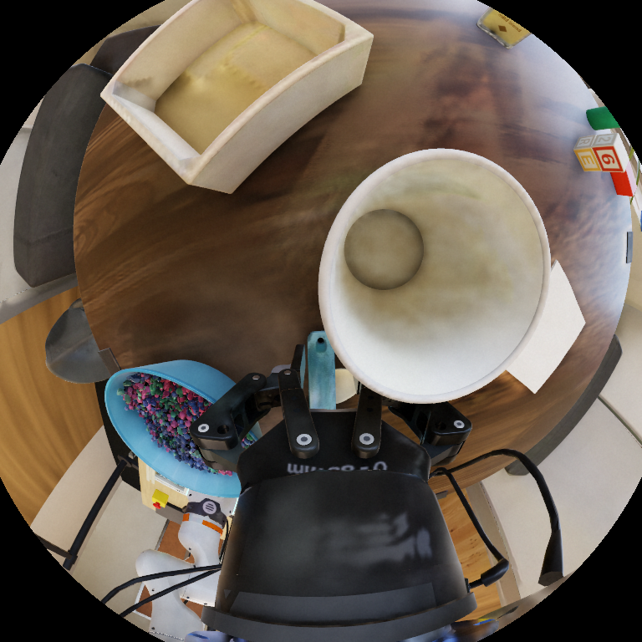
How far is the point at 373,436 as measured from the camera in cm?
9.1

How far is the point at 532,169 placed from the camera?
0.433ft

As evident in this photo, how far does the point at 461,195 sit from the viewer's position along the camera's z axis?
0.082 meters

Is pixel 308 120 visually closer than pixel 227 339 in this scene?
Yes

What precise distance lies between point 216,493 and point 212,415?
0.616ft

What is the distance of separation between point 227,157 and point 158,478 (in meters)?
1.036

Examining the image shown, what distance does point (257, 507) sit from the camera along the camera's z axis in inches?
2.03

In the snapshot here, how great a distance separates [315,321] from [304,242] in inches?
2.45

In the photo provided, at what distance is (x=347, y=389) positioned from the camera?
21.2cm

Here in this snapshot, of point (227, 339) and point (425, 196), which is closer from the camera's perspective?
point (425, 196)

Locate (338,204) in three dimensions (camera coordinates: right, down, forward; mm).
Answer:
(12, -82, 159)

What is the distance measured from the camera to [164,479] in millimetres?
660

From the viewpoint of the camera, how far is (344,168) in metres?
0.149

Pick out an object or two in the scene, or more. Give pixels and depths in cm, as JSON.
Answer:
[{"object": "white paper cup", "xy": [434, 315], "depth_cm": 12.9}, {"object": "wooden box", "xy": [282, 61], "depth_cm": 10.7}]

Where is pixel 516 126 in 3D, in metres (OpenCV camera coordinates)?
(0.172, -0.171, 0.118)

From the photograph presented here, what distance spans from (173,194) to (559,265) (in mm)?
361

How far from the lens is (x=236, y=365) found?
0.213 m

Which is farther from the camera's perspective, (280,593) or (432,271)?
(432,271)
